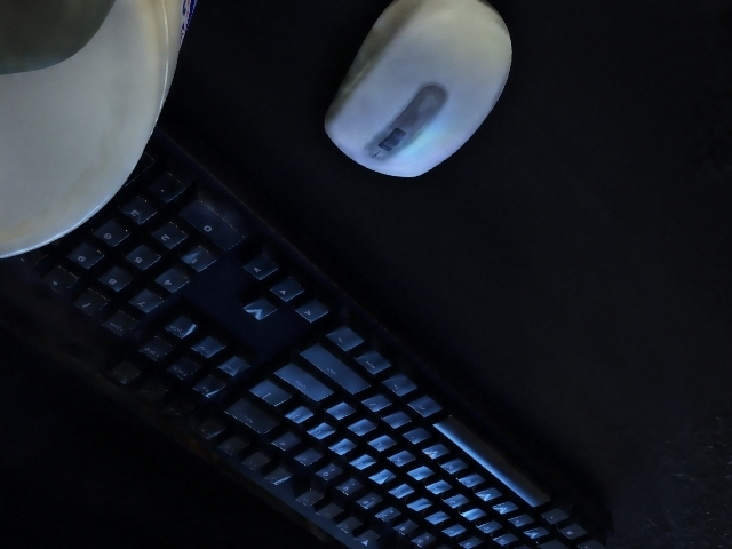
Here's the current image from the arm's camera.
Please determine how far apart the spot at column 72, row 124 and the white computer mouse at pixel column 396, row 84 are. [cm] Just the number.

20.8

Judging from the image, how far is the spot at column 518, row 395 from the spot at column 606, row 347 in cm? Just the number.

6.4

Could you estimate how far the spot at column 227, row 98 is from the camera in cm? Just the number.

39.4

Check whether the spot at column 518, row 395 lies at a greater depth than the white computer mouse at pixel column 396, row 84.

Yep

